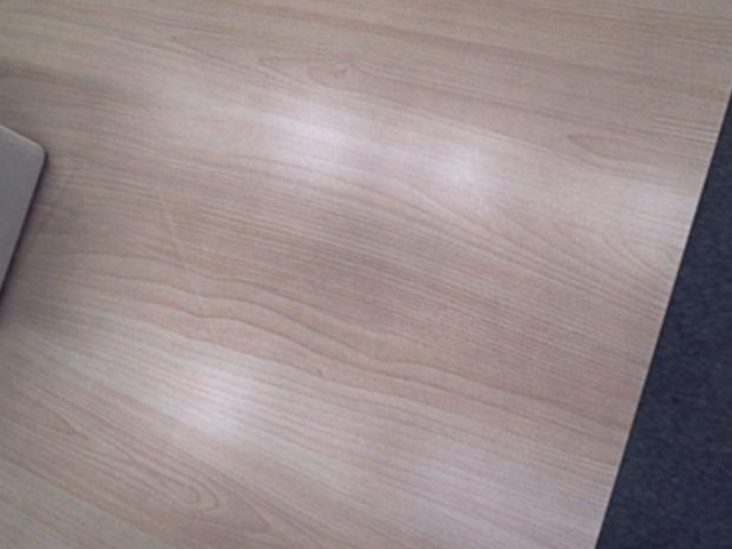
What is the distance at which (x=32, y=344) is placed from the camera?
309 millimetres

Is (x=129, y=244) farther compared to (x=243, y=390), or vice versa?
(x=129, y=244)

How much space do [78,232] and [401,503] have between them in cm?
29.9

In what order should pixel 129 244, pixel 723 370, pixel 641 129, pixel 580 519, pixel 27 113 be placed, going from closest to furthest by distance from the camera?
pixel 580 519 < pixel 641 129 < pixel 129 244 < pixel 27 113 < pixel 723 370

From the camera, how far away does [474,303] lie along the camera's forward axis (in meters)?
0.25

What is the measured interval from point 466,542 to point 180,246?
0.27 metres

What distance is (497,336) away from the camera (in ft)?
0.80

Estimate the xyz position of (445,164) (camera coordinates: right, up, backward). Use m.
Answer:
(0.051, 0.070, -0.267)

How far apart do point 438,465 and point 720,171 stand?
0.93 metres

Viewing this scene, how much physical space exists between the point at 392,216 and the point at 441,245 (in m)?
0.04

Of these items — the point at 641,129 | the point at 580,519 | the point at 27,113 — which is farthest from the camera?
the point at 27,113

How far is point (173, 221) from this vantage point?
11.84 inches

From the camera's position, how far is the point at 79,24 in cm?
34.5

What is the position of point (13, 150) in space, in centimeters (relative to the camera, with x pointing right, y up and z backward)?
(-24.9, 8.7, -30.5)

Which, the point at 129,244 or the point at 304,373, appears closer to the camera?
the point at 304,373

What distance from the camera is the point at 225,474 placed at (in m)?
0.26

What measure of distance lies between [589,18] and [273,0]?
216 mm

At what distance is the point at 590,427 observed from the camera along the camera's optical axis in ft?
0.74

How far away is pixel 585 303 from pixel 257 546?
25.0 centimetres

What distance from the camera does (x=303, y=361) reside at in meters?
0.27

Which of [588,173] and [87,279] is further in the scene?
[87,279]

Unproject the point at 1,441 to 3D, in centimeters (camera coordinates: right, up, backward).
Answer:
(-26.4, -12.2, -30.2)

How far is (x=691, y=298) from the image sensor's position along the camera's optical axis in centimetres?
78.7
